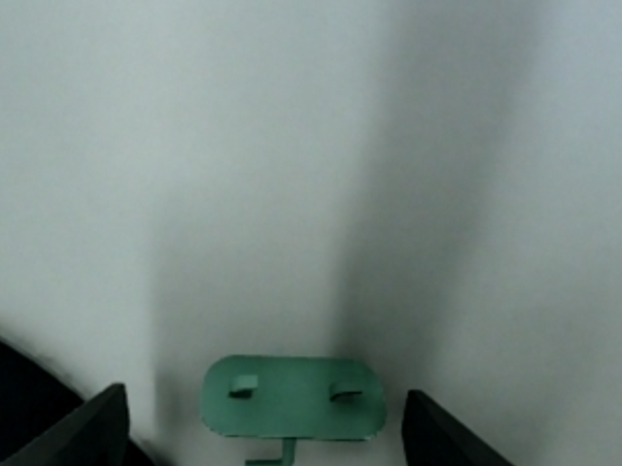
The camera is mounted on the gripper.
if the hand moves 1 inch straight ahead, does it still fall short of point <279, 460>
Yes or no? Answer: no
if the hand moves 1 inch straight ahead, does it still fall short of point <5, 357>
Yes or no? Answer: no
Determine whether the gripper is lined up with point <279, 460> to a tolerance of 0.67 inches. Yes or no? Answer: no
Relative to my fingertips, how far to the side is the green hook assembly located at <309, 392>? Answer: right 1.1 centimetres
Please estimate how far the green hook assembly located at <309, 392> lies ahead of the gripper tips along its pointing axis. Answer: about 0.6 centimetres
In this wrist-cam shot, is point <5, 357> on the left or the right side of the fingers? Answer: left
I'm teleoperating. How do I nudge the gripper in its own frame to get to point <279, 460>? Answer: right 0.4 centimetres, down 3.7 centimetres, forward 1.5 centimetres
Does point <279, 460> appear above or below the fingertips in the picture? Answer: below
